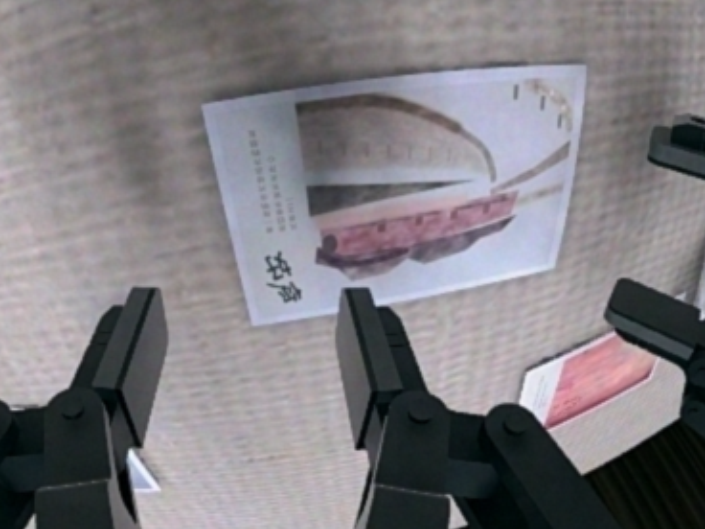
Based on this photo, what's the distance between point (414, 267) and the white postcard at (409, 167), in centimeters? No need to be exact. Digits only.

4

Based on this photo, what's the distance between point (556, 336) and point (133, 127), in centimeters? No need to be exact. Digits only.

23

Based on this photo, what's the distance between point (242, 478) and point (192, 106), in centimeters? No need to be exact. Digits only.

22

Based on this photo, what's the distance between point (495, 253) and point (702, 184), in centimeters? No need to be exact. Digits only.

15

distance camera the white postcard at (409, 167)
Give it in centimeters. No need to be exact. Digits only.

15

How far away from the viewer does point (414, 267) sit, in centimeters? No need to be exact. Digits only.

17

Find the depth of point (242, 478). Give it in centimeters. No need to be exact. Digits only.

24

